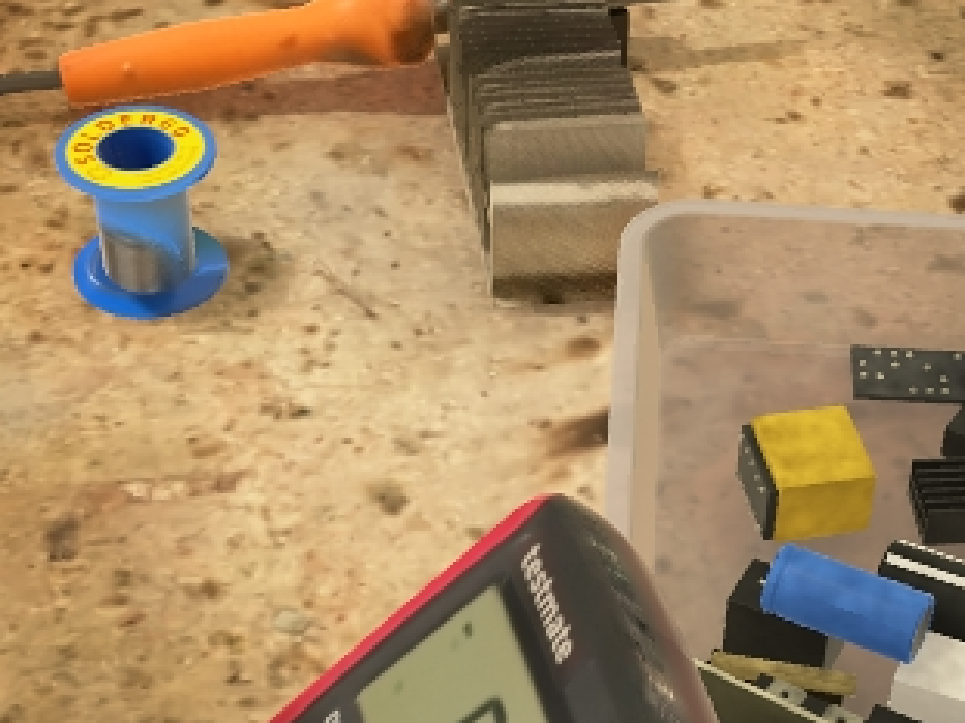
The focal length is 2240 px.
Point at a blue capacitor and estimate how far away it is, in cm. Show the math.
Position in the image: (851, 612)
Edges: (767, 574), (927, 632)
Apparent size = √((927 - 767)² + (632 - 574)²) = 170 px
True size ≈ 4.0 cm
Distance from the camera = focal length · true size / apparent size = 2240 · 4.0 / 170 = 52.7 cm
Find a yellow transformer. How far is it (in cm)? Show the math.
Position in the image: (777, 460)
Edges: (797, 411), (813, 536)
Apparent size = √((813 - 797)² + (536 - 411)²) = 126 px
True size ≈ 3.3 cm
Distance from the camera = focal length · true size / apparent size = 2240 · 3.3 / 126 = 58.7 cm
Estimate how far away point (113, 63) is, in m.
0.671
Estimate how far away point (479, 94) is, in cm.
62.7
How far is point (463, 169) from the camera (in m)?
0.671
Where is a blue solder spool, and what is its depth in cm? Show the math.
Position in the image: (144, 178)
Edges: (131, 105), (152, 318)
Apparent size = √((152 - 131)² + (318 - 105)²) = 214 px
True size ≈ 5.9 cm
Distance from the camera = focal length · true size / apparent size = 2240 · 5.9 / 214 = 61.8 cm
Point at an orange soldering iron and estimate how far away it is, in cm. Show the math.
Position in the image: (411, 23)
Edges: (251, 12), (258, 76)
Apparent size = √((258 - 251)² + (76 - 12)²) = 64 px
True size ≈ 1.9 cm
Distance from the camera = focal length · true size / apparent size = 2240 · 1.9 / 64 = 66.5 cm
